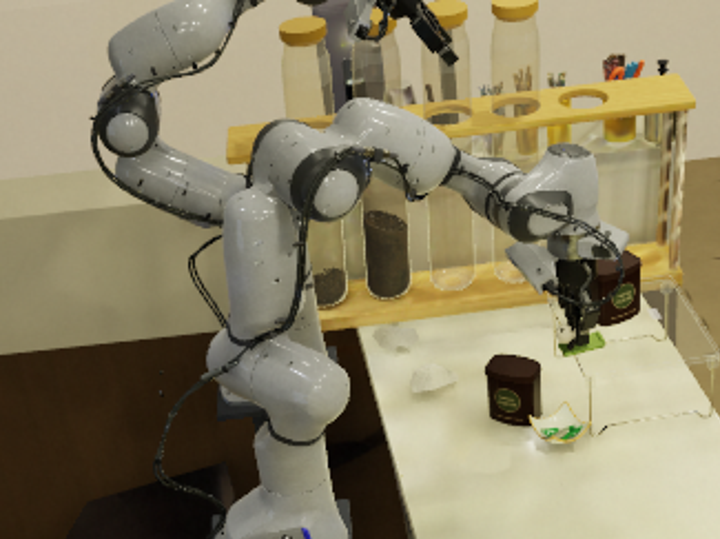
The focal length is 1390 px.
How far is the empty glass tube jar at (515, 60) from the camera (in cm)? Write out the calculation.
Actual span ~ 19.0 cm
Edge pixels: (515, 17), (515, 117)
Span in the image = 117 - 17 = 100 px
Depth = focal length * actual span / span in the image = 1390 * 19.0 / 100 = 264.1 cm
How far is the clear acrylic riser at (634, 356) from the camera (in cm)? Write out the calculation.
Actual span ~ 24.6 cm
Edge pixels: (580, 368), (713, 341)
Span in the image = sqrt((713 - 580)**2 + (368 - 341)**2) = 136 px
Depth = focal length * actual span / span in the image = 1390 * 24.6 / 136 = 251.4 cm
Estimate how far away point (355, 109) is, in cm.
197.0
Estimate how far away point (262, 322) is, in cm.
202.0
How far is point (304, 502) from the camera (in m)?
2.205
